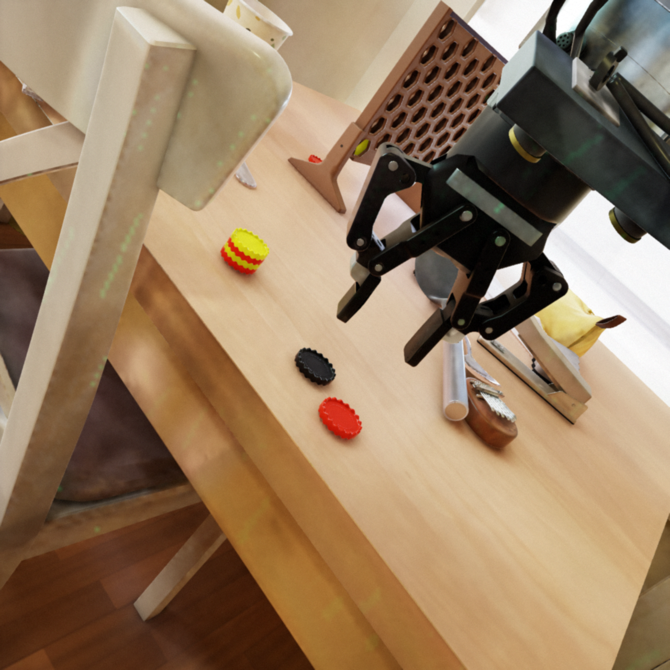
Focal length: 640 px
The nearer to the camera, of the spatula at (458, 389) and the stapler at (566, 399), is the spatula.
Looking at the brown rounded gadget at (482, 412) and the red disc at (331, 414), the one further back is the brown rounded gadget.
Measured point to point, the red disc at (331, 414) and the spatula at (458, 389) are 0.155 m apart.
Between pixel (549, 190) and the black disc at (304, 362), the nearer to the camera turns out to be pixel (549, 190).
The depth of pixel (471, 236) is 0.367 m.
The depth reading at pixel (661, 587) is 1.145 m.
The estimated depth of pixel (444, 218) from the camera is 0.356 m.
